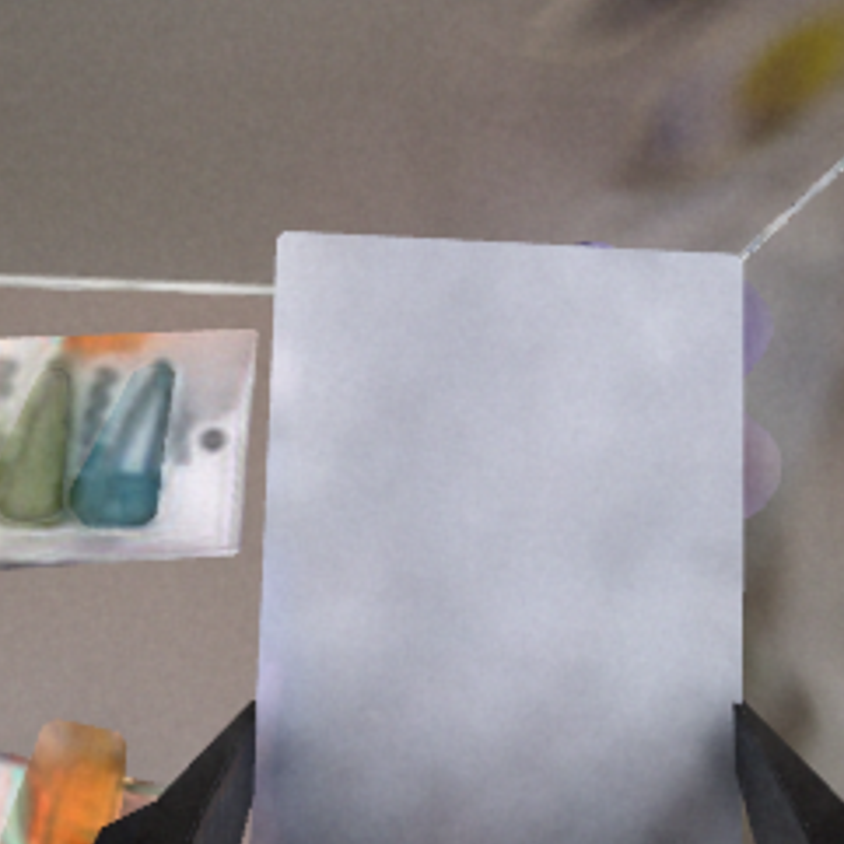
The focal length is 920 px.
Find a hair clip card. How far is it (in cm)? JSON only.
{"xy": [131, 407], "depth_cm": 24.3}
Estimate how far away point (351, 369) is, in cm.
14.7
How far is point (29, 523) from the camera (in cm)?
23.5
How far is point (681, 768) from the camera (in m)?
0.142
